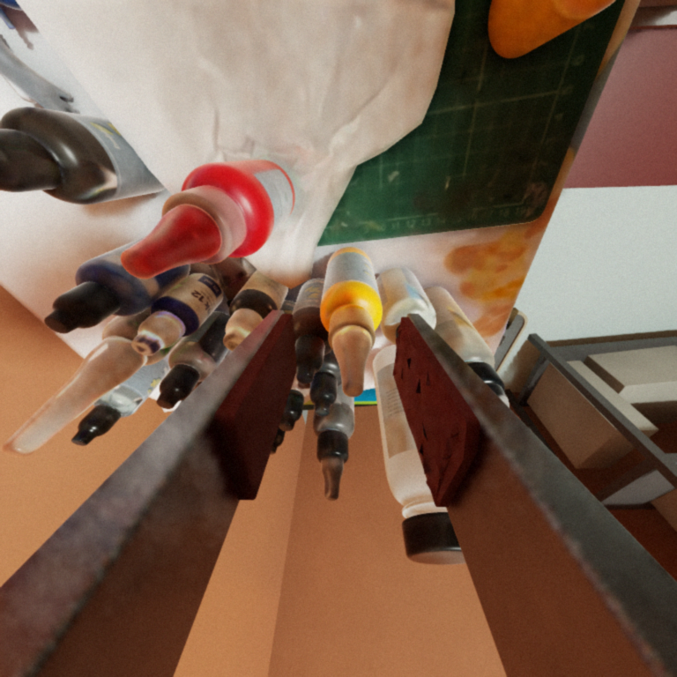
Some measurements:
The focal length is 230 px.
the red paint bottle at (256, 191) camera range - 88 millimeters.
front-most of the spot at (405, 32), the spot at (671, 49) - The spot at (405, 32).
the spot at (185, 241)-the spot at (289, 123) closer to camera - The spot at (185, 241).
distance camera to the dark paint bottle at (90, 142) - 97 millimeters.
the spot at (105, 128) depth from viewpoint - 106 millimeters.
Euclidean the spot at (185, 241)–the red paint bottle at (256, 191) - 40 millimeters.
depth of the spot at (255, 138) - 125 millimeters.
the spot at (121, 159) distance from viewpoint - 109 millimeters.
